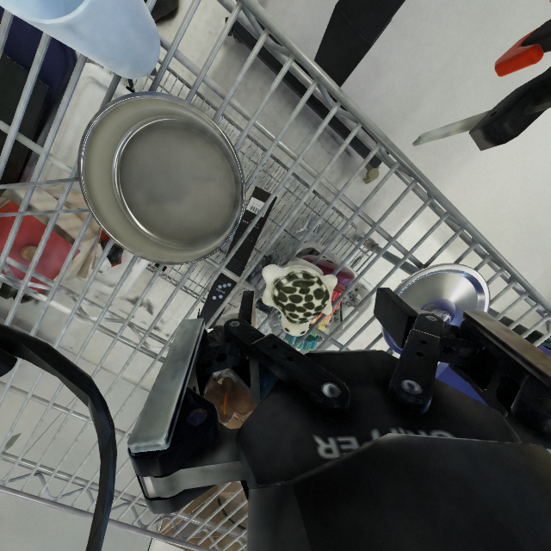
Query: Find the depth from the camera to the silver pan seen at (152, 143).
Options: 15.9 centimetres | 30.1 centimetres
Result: 15.9 centimetres
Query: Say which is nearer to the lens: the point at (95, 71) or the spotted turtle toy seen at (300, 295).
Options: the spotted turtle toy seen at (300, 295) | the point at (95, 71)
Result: the spotted turtle toy seen at (300, 295)
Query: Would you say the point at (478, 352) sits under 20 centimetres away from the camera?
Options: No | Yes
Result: Yes
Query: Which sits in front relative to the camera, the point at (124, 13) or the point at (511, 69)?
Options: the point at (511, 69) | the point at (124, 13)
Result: the point at (124, 13)
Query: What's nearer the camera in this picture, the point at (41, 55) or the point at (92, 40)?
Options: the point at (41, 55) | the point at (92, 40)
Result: the point at (92, 40)
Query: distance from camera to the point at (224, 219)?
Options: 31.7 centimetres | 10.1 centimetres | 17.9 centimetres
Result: 17.9 centimetres
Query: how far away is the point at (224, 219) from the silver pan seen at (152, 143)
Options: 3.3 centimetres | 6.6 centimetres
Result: 6.6 centimetres
